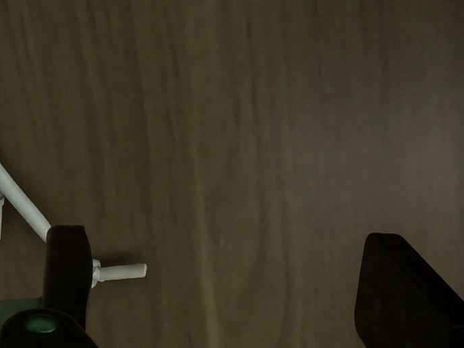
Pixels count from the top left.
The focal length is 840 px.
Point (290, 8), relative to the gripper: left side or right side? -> Right.
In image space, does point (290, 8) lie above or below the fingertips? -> Above.
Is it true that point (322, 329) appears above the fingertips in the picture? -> No.
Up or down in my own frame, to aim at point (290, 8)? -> Up.
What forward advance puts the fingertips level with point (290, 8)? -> Roughly 6.0 inches.
